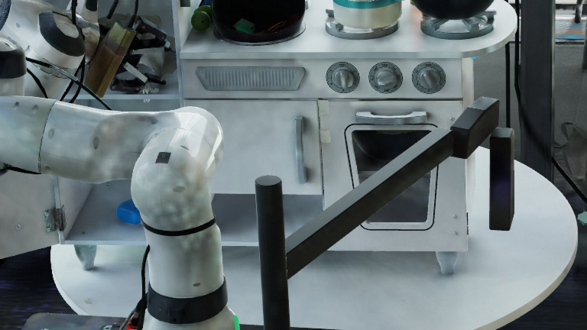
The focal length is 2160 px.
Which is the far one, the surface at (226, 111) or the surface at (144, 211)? My answer is the surface at (226, 111).
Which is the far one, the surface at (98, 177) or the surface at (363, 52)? My answer is the surface at (363, 52).
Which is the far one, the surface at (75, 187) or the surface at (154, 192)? My answer is the surface at (75, 187).
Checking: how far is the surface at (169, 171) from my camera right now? 10.0 feet from the camera.
